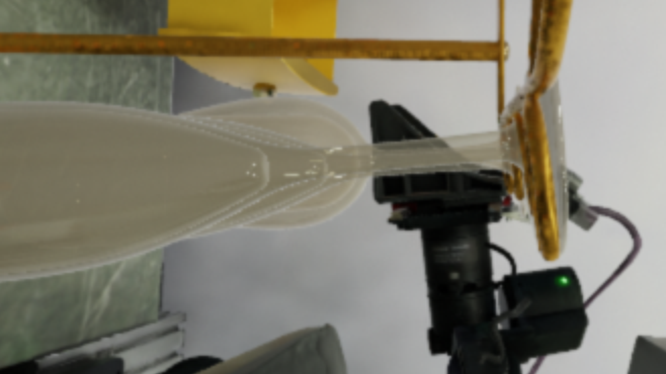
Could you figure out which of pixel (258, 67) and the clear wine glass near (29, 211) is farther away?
Probably pixel (258, 67).
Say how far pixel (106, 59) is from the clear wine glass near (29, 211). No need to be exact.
Roughly 48 cm.
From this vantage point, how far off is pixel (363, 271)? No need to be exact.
Roughly 82 cm.
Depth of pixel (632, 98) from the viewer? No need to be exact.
77 cm, roughly.
